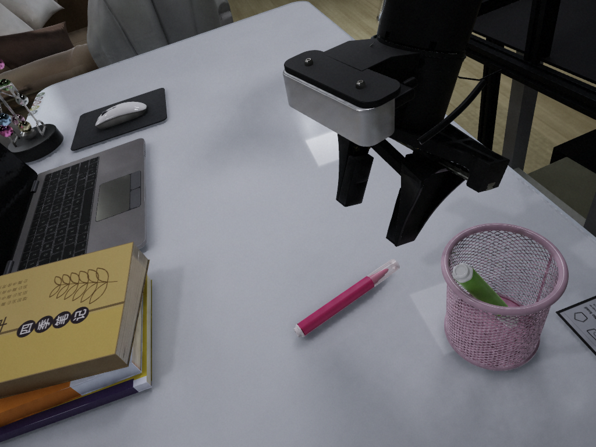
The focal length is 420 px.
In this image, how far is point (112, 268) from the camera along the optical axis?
46.4 centimetres

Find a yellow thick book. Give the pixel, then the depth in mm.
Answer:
(76,305), 439 mm

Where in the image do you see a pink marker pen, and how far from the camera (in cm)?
(313,323), 41.9 cm

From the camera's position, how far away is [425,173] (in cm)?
26.6

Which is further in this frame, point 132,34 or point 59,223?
point 132,34

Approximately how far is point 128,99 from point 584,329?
924 millimetres

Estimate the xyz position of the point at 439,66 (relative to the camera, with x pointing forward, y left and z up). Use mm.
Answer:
(253, -85, 94)

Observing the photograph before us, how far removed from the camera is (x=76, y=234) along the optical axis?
61.0 centimetres

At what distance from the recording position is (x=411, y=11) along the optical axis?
24.0cm

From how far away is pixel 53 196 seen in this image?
0.701 metres

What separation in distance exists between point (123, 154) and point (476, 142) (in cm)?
64.7

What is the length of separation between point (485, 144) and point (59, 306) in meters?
1.122

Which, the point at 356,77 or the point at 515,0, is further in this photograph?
the point at 515,0

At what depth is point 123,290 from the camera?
0.440 metres

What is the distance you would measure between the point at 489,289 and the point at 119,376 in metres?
0.349

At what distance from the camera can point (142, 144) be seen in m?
0.759

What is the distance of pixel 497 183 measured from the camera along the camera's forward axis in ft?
0.836

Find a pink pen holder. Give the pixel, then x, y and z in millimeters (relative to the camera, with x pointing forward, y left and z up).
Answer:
(511, 347), at (332, -169, -97)

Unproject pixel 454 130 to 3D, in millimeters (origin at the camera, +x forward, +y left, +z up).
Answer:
(286, -106, 63)

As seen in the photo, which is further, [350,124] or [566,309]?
[566,309]
